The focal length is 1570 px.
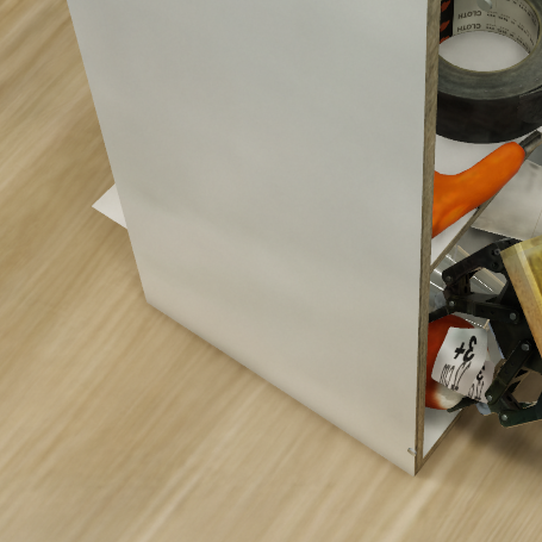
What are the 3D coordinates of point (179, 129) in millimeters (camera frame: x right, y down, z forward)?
(-64, -98, 1114)

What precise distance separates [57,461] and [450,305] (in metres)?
0.366

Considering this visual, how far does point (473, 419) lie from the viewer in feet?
4.359

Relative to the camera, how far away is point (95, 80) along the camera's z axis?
114.4cm

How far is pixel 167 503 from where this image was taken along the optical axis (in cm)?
130.7

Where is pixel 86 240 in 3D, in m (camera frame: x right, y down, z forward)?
(-0.168, -0.028, 1.453)

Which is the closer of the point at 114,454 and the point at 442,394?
the point at 442,394

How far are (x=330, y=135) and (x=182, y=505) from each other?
44.2 cm

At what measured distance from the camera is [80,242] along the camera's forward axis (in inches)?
57.18

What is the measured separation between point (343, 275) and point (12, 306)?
0.419 meters

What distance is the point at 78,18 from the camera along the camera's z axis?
3.580 feet

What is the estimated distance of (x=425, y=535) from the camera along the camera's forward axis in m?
1.275

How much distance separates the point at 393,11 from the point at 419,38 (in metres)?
0.020

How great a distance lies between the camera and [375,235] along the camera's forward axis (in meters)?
1.036

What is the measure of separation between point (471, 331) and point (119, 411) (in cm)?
32.2

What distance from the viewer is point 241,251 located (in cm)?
119.7

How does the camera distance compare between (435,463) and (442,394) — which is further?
(435,463)

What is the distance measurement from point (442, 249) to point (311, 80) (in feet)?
0.554

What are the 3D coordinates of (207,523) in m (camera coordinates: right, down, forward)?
(-0.052, 0.208, 1.295)

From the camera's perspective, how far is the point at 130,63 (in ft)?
3.573
